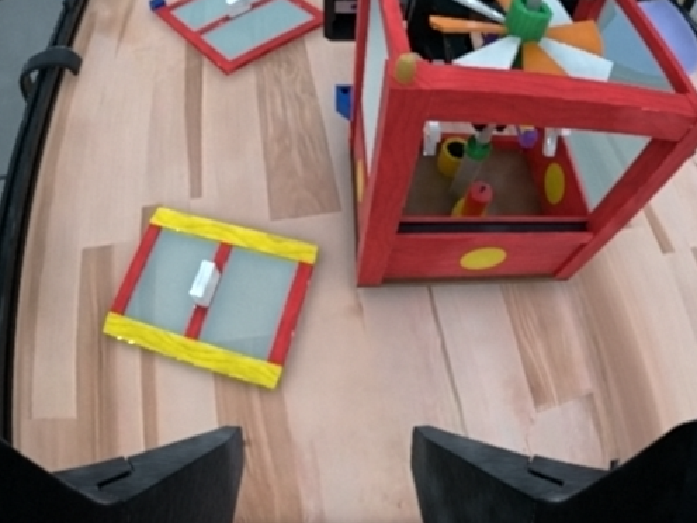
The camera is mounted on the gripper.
Input: How far does the fan at pixel (519,37) lie from the point of view of this shot? Report lengths in inches. Just the number.
Output: 6.9
Input: The door at pixel (274,17) vs the surface at (392,227): how much deeper into the scene is the first? Report lengths in inches. Just the number.
Output: 6.8
Input: If you measured straight from the door at pixel (274,17) to the pane at pixel (232,314) with a ruler, what would you get? Report lengths in inches. Just the number.
Output: 11.1
Input: Which is nearer to the camera, would you say: the pane at pixel (232,314) or the surface at (346,141)?
Output: pane at pixel (232,314)
